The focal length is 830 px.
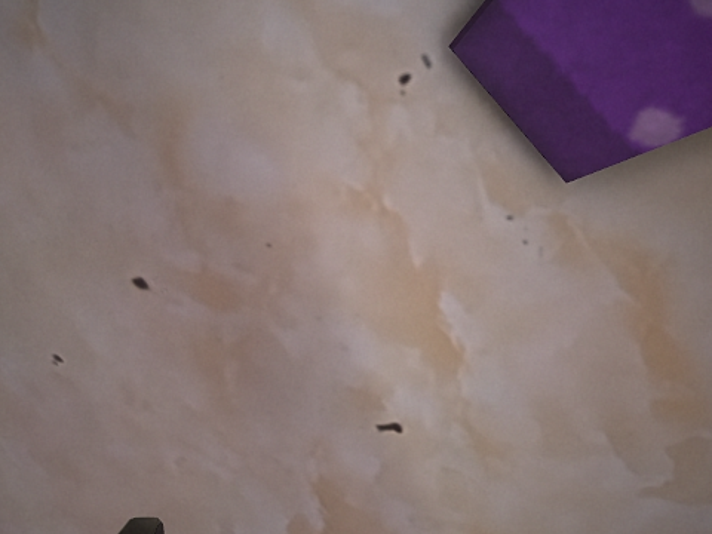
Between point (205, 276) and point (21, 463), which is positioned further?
point (21, 463)

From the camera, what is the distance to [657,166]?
16.6cm

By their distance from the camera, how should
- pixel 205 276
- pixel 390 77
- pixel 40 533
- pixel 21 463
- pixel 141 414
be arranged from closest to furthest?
pixel 390 77, pixel 205 276, pixel 141 414, pixel 21 463, pixel 40 533

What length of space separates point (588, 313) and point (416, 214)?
0.145 feet

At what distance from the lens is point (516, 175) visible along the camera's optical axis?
0.178 meters

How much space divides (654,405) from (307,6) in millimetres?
119

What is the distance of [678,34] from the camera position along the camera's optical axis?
0.465ft

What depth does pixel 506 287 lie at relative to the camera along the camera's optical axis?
193 millimetres

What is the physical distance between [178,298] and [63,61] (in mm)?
71

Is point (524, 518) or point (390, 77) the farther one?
point (524, 518)

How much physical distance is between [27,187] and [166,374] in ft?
0.227

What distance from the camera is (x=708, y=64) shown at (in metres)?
0.142

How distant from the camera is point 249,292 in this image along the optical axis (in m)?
0.224

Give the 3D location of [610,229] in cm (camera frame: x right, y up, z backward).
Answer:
(5.3, 0.8, -17.7)

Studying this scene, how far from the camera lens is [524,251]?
0.187 meters

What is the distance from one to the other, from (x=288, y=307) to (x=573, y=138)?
92 mm

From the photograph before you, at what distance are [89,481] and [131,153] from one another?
5.79 inches

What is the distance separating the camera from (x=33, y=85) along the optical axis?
213mm

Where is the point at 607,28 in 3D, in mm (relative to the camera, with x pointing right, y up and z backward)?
(43, 41, -146)

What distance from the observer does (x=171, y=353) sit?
249mm

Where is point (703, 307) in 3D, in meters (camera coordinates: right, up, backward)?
(0.073, -0.009, -0.178)

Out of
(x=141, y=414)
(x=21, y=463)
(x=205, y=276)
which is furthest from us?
(x=21, y=463)

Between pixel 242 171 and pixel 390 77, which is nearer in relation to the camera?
pixel 390 77
